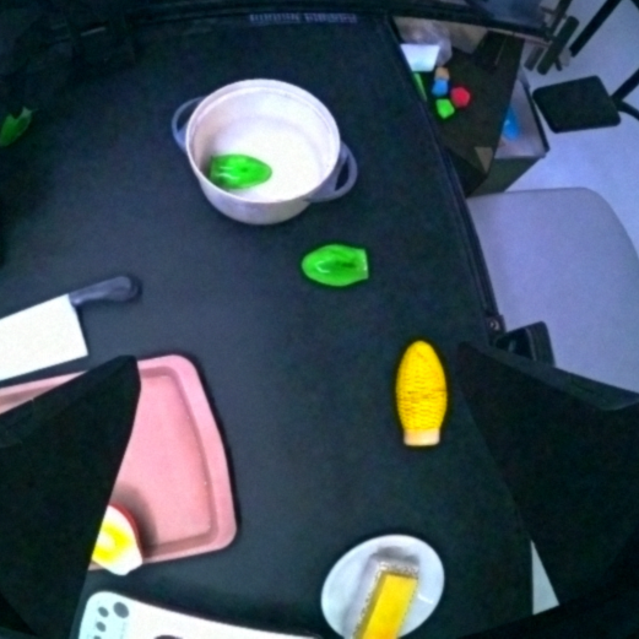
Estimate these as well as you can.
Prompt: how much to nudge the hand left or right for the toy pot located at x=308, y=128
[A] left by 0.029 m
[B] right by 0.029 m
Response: B

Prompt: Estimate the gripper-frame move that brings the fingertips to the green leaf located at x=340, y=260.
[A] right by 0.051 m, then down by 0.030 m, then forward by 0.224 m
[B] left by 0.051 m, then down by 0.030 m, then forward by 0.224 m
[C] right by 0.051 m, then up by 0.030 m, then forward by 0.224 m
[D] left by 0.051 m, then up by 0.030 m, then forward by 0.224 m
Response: A

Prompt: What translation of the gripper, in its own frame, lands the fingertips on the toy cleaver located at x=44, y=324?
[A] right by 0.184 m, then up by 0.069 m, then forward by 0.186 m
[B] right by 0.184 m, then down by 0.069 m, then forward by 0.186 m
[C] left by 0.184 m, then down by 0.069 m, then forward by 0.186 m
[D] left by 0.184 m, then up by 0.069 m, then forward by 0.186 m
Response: C

